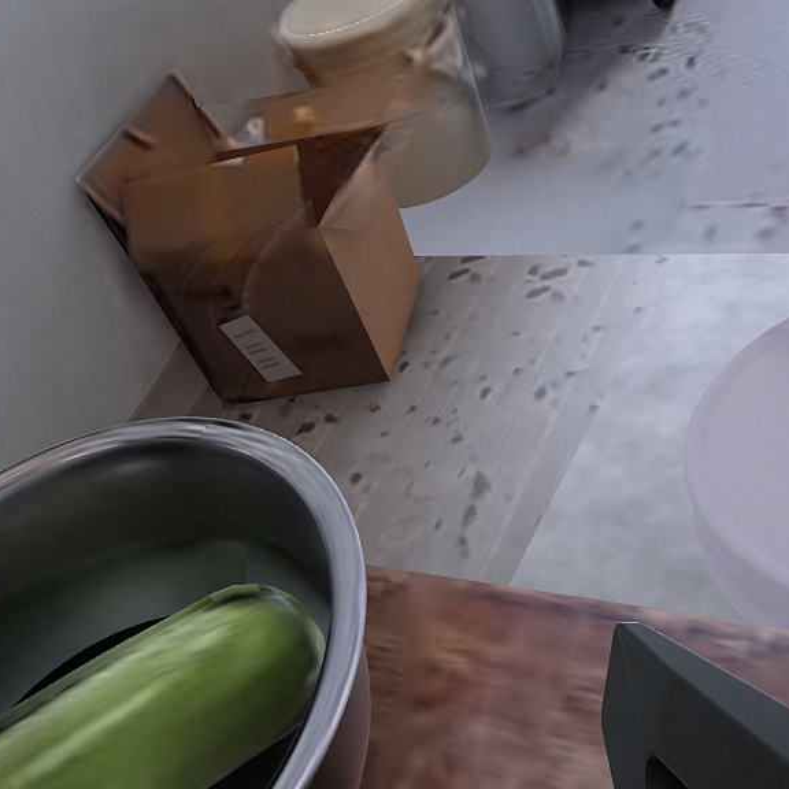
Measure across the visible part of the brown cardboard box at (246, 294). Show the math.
Actual span: about 49.5 cm
Endpoints: (244, 403), (251, 98)
Apparent span = sqrt((251 - 244)^2 + (403 - 98)^2) = 305 px
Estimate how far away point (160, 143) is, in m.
1.862
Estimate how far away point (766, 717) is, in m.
0.096
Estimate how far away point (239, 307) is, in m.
1.809
